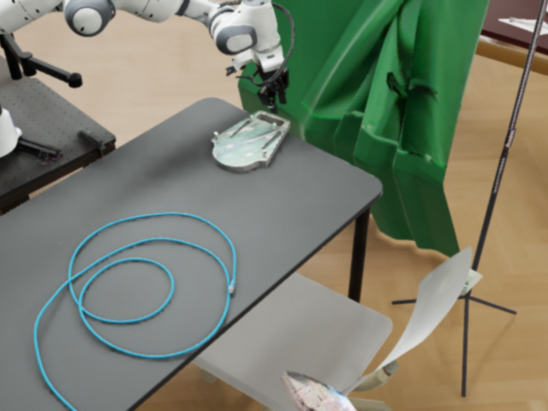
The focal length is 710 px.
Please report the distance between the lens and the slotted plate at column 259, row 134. roughly 6.8 ft
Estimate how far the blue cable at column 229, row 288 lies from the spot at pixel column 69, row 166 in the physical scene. roughly 2.2 ft
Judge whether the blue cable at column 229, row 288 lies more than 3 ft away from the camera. yes
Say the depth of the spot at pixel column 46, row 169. roughly 6.4 ft
